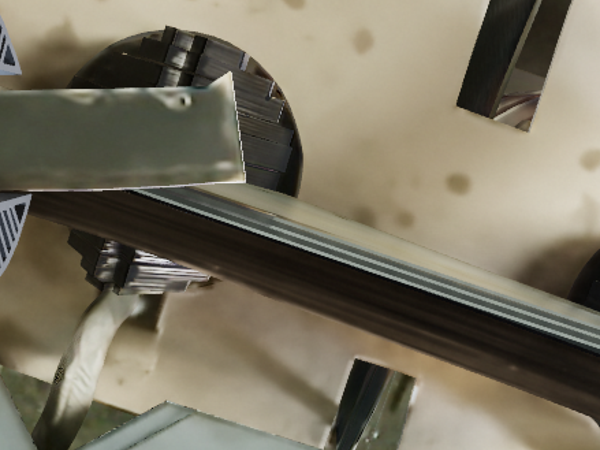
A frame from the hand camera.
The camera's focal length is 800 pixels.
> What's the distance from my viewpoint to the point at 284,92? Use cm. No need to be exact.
29 centimeters
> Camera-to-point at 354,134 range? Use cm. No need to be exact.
29 centimeters
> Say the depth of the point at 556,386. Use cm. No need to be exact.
22 centimeters
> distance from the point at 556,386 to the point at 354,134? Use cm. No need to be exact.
11 centimeters
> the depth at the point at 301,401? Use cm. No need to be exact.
30 centimeters
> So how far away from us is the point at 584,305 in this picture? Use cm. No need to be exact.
29 centimeters
